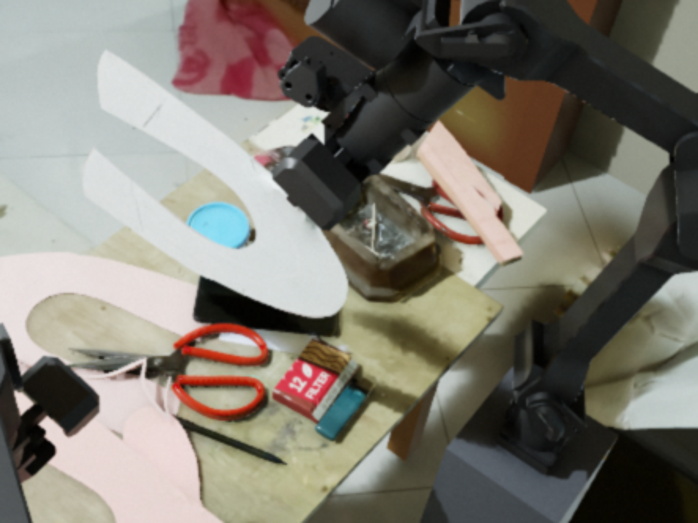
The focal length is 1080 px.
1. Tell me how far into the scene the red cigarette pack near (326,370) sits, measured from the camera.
116.9 centimetres.
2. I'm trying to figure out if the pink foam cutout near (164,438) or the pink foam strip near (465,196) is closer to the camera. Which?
The pink foam cutout.
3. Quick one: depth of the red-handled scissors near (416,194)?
137.2 centimetres.
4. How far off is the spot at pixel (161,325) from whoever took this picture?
120.3 centimetres.
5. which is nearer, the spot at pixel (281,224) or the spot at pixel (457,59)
The spot at pixel (457,59).
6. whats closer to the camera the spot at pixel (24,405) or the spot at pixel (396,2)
The spot at pixel (396,2).
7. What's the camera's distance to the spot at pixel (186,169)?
220.8 centimetres.
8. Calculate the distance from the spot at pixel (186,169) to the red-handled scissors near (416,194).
93.9 centimetres.
